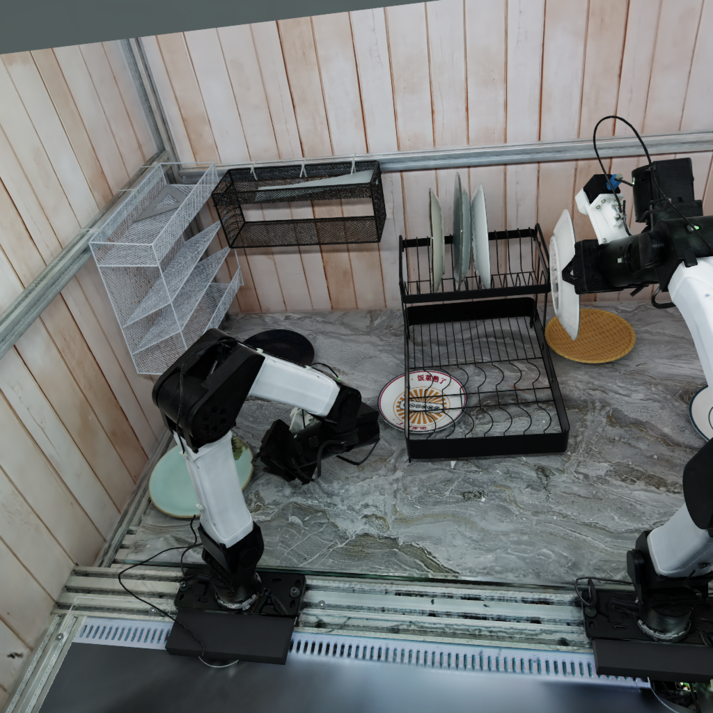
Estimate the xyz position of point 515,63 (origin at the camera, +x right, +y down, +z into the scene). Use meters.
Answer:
(0.298, -0.550, 1.213)

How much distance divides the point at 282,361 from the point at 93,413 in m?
0.50

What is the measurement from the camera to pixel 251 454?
122.6 cm

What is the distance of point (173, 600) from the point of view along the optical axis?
3.417 feet

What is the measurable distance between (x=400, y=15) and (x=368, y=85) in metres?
0.14

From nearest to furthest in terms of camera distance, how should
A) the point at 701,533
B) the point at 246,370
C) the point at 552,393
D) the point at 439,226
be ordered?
the point at 701,533, the point at 246,370, the point at 439,226, the point at 552,393

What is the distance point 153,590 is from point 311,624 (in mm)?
276

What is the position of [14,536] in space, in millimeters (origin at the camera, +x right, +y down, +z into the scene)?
(-519, 274, 983)

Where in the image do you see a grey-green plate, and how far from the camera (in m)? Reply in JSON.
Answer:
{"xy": [459, 238], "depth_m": 1.270}

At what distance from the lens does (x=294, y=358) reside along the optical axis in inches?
57.28

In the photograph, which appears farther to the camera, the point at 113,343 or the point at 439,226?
the point at 113,343

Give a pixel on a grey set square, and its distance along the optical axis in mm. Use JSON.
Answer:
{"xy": [176, 195], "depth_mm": 1305}

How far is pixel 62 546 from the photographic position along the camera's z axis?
3.569 ft

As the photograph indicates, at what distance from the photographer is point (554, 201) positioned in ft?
4.50

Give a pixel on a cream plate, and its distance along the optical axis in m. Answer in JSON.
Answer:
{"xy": [436, 276], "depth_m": 1.139}

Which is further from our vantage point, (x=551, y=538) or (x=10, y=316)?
(x=551, y=538)

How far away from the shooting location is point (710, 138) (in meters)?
1.19

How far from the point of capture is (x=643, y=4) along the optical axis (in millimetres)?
1117

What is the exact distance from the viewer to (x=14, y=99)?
99.3cm

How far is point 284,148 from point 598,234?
2.579 feet
